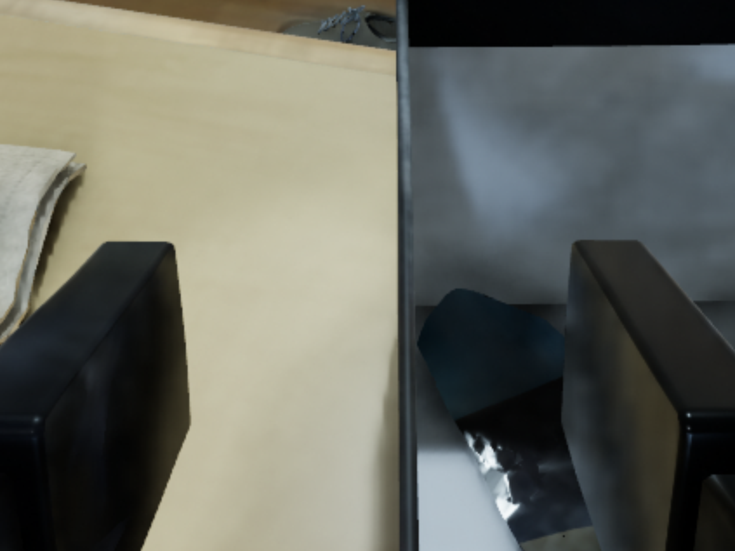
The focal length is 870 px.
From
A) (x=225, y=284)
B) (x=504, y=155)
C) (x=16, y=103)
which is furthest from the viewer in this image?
(x=16, y=103)

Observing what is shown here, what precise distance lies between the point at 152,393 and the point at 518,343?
6.65 inches

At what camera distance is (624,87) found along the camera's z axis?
193 millimetres

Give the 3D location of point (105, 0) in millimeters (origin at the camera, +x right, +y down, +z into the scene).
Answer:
(-519, -543, 1745)

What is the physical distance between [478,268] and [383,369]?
0.128ft

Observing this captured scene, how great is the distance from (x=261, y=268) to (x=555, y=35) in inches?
4.85

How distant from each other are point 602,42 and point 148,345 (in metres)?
0.139

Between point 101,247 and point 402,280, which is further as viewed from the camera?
point 402,280

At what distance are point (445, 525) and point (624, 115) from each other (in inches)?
4.19

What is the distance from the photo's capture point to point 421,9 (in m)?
0.179

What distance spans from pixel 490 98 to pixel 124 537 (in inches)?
5.80

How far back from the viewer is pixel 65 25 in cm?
35.6

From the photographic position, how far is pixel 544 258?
238mm

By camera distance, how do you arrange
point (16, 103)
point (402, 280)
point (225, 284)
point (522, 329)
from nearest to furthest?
1. point (402, 280)
2. point (522, 329)
3. point (225, 284)
4. point (16, 103)

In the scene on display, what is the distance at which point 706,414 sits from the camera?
5.3 cm

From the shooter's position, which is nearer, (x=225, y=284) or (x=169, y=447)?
(x=169, y=447)

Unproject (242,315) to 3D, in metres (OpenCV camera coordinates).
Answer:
(-0.037, 0.012, 0.259)

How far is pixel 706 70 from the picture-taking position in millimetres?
189

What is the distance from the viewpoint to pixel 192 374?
9.69 inches

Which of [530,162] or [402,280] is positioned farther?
[530,162]

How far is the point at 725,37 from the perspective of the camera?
182mm

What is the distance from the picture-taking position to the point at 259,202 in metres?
0.289

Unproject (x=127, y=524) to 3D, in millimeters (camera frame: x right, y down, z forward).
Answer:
(-19, 20, 71)
